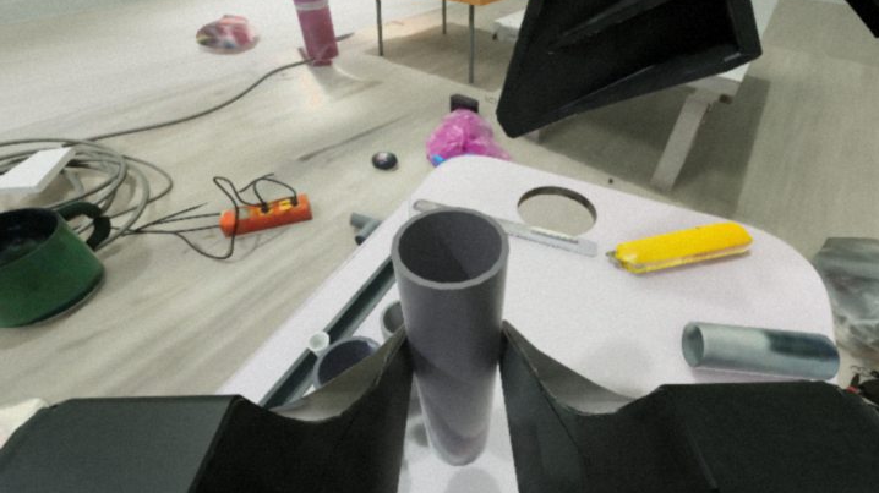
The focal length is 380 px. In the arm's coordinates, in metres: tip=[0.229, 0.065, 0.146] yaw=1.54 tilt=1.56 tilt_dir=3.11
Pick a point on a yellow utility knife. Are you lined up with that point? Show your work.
Yellow utility knife: at (660, 256)
Going straight down, the gripper lands at: (455, 444)
Gap right in the picture ≈ 0.183 m
Gap up in the picture ≈ 0.148 m
Picture right, in the arm's axes = (cos(yaw), sin(yaw)) = (cos(1.54), sin(1.54)) = (0.031, 1.000)
Picture up, in the arm's axes = (-sin(yaw), cos(yaw)) = (-1.000, 0.031)
Move = gap right × picture right + gap up × picture up = 0.183 × (0.031, 1.000) + 0.148 × (-1.000, 0.031) = (-0.142, 0.188) m
Goal = tip + move = (0.229, 0.065) + (-0.142, 0.188) = (0.087, 0.253) m
Distance to move = √((-0.142)² + 0.188²) = 0.236 m
Lined up (within 0.02 m)? 0.236 ≥ 0.02, so no
